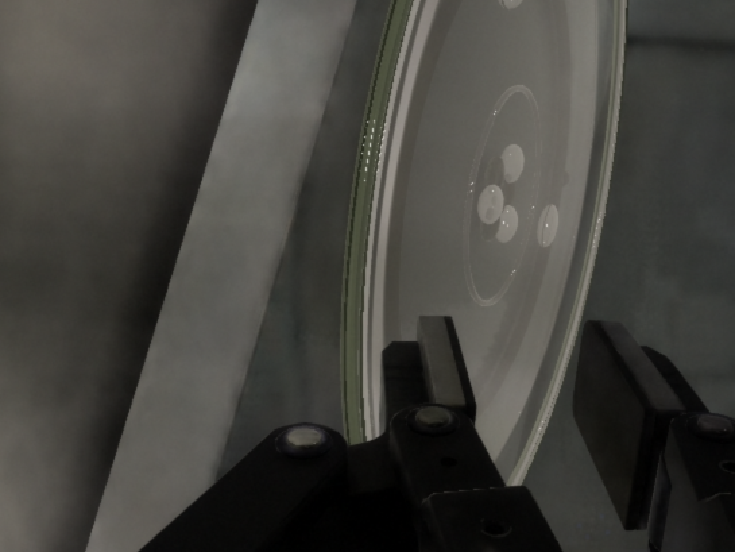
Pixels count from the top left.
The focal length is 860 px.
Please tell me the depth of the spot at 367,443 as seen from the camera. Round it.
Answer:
~13 centimeters
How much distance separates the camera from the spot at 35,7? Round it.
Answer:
~17 centimeters
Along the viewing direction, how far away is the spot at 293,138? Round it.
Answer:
~20 centimeters
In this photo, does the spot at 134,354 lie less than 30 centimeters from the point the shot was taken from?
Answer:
yep
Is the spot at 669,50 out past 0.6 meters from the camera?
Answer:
nope
